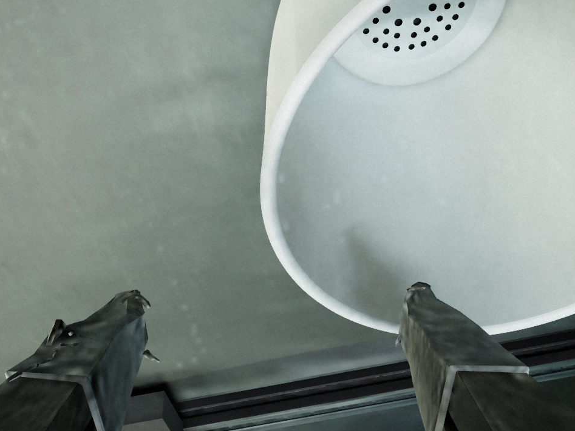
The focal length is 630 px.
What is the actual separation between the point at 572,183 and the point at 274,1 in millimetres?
122

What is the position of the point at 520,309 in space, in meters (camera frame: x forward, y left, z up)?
(0.193, -0.072, -0.029)

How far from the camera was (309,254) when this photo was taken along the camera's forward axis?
0.577 feet

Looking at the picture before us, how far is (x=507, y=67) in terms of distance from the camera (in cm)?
24.0

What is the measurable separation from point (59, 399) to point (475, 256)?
15.3 cm

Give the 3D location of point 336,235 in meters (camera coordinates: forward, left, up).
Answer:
(0.197, -0.015, -0.006)

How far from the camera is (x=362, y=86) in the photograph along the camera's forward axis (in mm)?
250

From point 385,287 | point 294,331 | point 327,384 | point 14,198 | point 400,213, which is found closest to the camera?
point 385,287

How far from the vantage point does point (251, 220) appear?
0.988 feet

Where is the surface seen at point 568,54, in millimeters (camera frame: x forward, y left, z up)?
(218, -97, 56)

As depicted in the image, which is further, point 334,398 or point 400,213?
point 334,398

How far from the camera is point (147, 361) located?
0.368m

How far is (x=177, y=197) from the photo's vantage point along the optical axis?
28.8 cm

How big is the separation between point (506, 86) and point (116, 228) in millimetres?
183

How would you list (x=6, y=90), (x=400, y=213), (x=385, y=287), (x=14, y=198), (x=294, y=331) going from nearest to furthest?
1. (x=385, y=287)
2. (x=400, y=213)
3. (x=6, y=90)
4. (x=14, y=198)
5. (x=294, y=331)

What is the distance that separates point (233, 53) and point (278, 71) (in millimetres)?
100

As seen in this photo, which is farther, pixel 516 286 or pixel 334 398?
pixel 334 398

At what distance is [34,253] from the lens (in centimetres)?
30.2

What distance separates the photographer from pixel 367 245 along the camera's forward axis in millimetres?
204

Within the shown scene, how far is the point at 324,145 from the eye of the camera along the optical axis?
0.735 ft

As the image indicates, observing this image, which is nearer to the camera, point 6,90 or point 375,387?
point 6,90

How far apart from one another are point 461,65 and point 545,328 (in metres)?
0.206

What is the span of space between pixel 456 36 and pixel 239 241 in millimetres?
138
